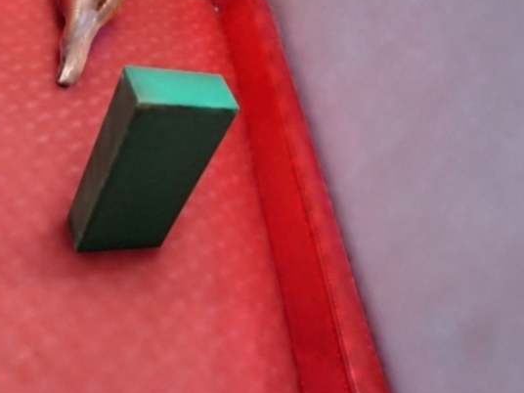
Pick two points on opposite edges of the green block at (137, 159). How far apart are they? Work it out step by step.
Actual size ≈ 3.1 cm
Edges: (94, 143), (197, 182)
Size in the image = sqrt((197 - 94)^2 + (182 - 143)^2) = 110 px
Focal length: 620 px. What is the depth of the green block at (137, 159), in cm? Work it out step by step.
Distance from the camera = focal length * actual size / size in the image = 620 * 3.1 / 110 = 17.5 cm
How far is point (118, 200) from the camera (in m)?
0.173
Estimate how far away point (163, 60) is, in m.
0.272
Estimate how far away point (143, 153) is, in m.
0.161
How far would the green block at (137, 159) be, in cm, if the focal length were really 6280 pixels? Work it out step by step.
Distance from the camera = focal length * actual size / size in the image = 6280 * 3.1 / 110 = 177.0 cm
